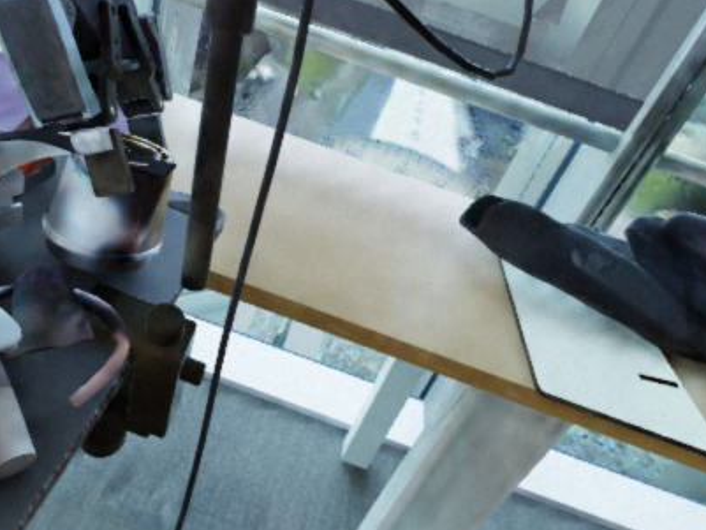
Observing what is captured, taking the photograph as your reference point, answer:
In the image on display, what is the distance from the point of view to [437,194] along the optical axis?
899mm

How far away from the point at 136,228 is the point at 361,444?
1.06 m

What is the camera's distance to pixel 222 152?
0.23 meters

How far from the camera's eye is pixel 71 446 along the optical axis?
0.23 m

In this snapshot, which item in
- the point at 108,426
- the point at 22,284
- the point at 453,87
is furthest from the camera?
the point at 453,87

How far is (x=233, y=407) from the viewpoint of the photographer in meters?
1.28

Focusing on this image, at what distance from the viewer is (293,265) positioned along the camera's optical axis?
576 millimetres

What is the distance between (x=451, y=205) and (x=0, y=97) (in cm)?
71.9

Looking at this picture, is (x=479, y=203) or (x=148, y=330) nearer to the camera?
(x=148, y=330)

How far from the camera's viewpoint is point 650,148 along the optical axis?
0.91 m

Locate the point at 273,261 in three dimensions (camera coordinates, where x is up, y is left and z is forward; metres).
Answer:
(0.006, 0.094, 0.568)

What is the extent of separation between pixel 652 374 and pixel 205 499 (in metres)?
0.88

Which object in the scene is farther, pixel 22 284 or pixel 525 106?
pixel 525 106

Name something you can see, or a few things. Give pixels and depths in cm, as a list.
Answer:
- metal cup (115, 240): 28.0 cm
- dark jacket (699, 309): 69.4 cm

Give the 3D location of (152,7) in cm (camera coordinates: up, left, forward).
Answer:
(55.7, 43.5, 98.7)

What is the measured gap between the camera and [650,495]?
1.54 meters

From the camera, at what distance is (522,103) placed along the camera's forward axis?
0.91 meters

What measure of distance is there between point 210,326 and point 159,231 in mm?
1182
